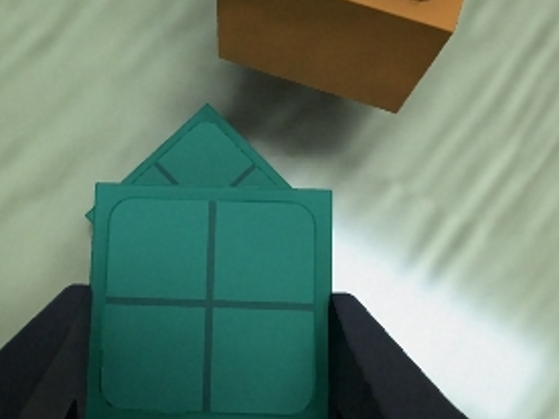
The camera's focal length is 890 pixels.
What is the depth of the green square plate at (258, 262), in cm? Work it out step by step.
Actual size ≈ 3.1 cm
Opposite edges: (91, 305), (327, 313)
Size in the image = √((327 - 91)² + (313 - 305)²) = 236 px
Distance = focal length × actual size / size in the image = 890 × 3.1 / 236 = 11.7 cm
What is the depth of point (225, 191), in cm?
11.9
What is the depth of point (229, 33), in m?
0.14
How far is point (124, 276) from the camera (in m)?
0.11
